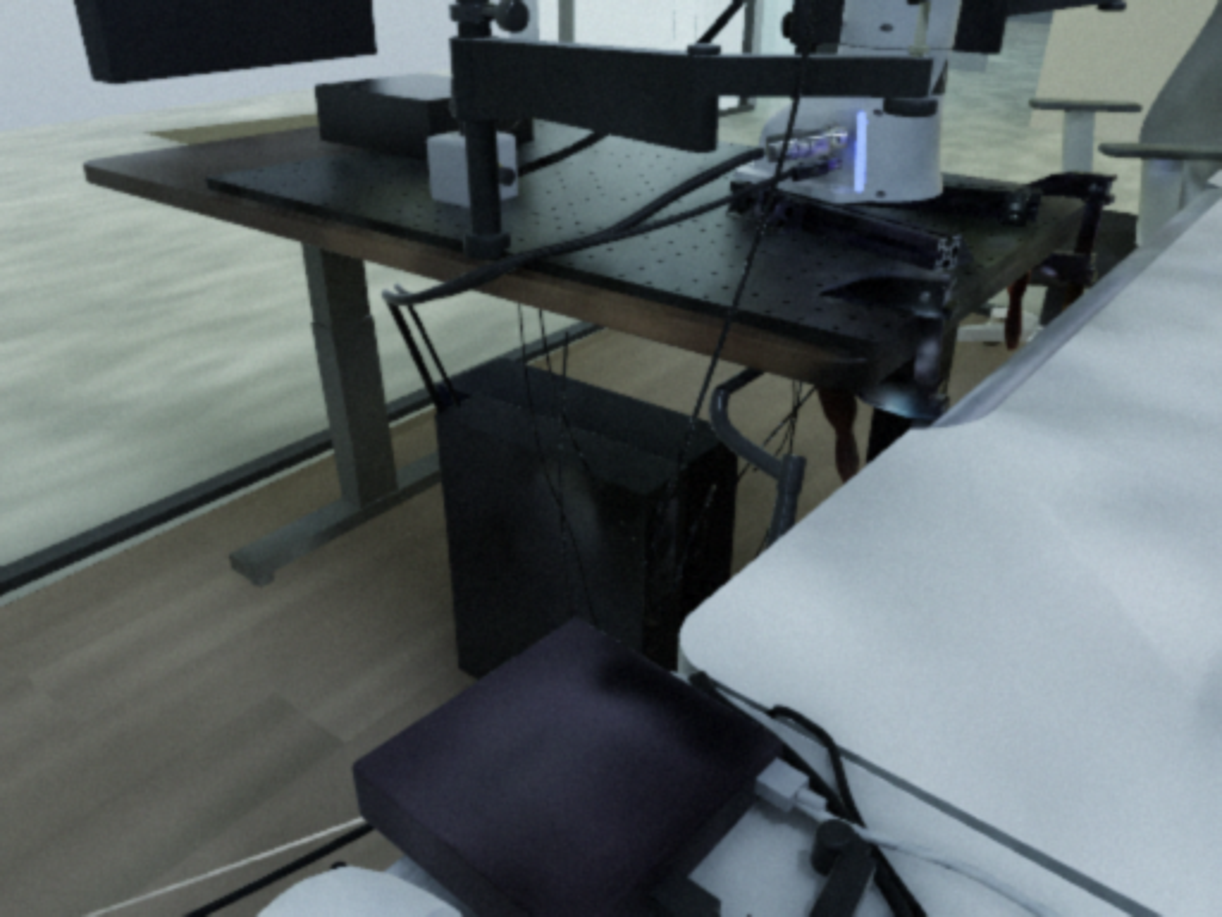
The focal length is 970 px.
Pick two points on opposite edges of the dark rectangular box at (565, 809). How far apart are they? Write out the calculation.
Real size ≈ 13.0 cm
Endpoints: (468, 909), (689, 683)
Size in pixels = √((689 - 468)² + (909 - 683)²) = 316 px
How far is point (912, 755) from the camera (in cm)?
42.0
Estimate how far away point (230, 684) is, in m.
1.49
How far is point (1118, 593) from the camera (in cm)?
52.3
